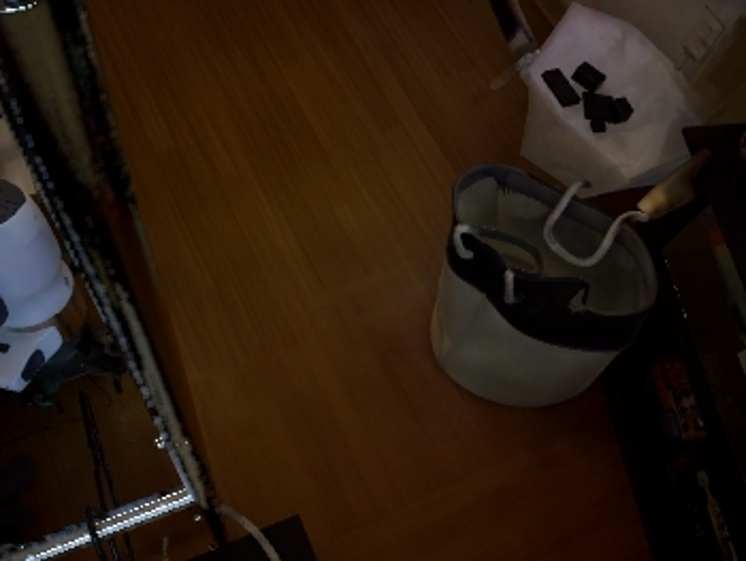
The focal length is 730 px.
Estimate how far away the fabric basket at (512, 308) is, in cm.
129.6
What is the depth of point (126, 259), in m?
0.225
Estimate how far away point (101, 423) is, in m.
1.544
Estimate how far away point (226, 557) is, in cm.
102.8
